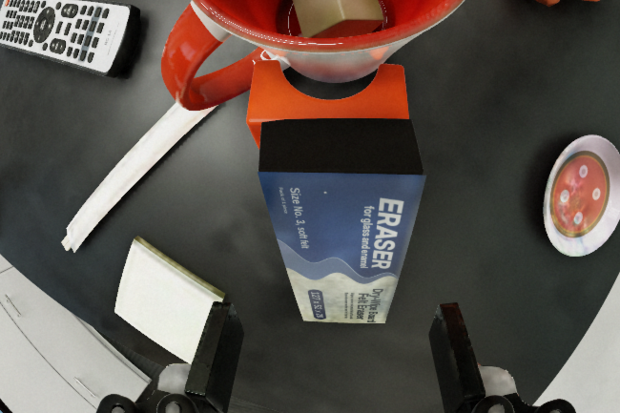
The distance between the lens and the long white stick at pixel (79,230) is 19 cm.
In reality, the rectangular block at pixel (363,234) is 5 cm wide.
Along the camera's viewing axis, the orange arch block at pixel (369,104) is 11 cm out.
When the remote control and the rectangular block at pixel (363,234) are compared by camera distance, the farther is the remote control.
